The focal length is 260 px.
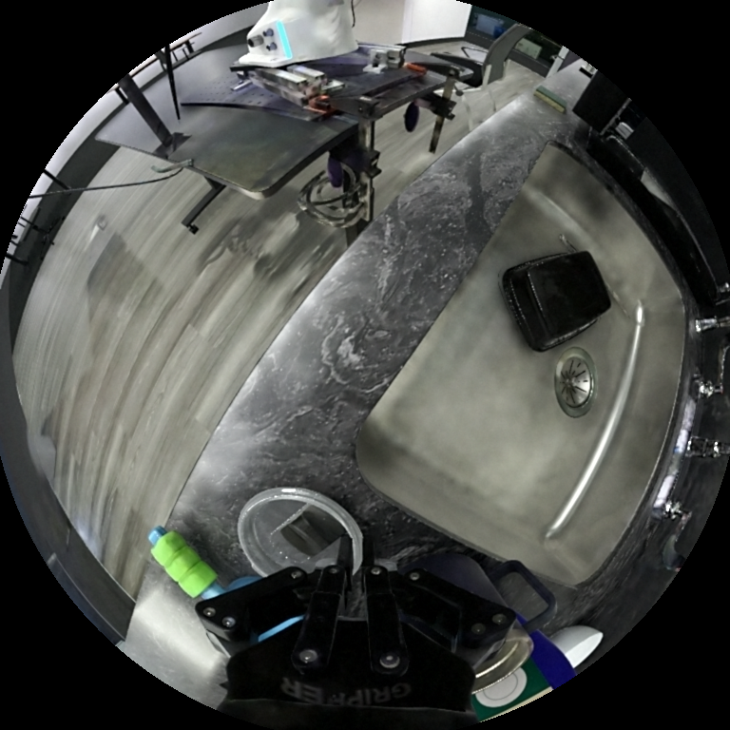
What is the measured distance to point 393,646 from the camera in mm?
48

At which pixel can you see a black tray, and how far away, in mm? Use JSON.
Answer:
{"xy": [540, 313], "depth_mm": 288}

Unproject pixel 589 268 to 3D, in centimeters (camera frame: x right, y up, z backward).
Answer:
(36.7, 15.8, -28.9)

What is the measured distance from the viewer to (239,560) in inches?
6.27

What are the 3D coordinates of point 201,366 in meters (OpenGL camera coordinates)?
(-0.762, -0.007, -1.046)

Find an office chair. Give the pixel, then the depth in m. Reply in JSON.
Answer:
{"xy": [456, 92], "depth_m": 0.803}

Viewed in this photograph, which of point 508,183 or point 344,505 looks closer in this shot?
point 344,505

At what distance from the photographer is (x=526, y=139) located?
0.20m

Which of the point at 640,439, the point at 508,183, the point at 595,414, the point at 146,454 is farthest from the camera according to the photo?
the point at 146,454

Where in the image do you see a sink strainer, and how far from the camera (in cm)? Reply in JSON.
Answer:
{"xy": [574, 393], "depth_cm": 34.2}

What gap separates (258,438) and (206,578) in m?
0.13

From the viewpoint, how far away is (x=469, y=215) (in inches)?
7.38

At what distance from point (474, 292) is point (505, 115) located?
0.957 ft

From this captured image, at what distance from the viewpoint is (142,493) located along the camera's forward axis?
97.6 centimetres

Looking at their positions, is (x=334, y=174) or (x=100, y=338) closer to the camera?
(x=334, y=174)

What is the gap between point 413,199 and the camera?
0.618 feet

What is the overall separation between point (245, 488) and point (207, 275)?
128.3 cm

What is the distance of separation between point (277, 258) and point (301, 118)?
3.062ft

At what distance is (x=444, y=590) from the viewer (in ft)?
0.26

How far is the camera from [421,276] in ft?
0.59
